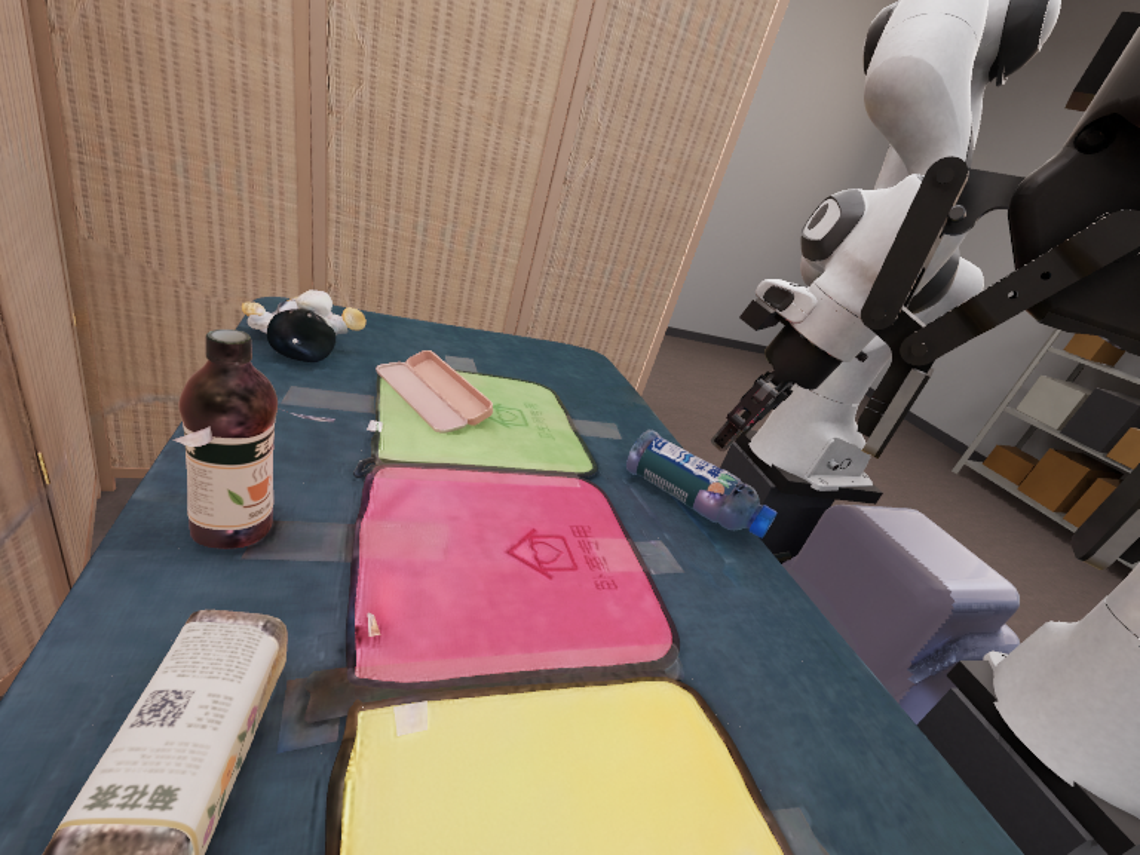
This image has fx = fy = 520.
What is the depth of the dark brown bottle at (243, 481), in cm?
44.2
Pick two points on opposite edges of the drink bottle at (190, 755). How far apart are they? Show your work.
True size ≈ 6.7 cm
Endpoints: (127, 716), (234, 782)
Size in pixels = √((234 − 127)² + (782 − 716)²) = 126 px
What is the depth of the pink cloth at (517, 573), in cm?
53.7
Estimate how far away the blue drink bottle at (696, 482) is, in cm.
67.4
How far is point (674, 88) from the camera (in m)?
1.291
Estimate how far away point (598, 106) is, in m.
1.249
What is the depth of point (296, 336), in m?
0.755
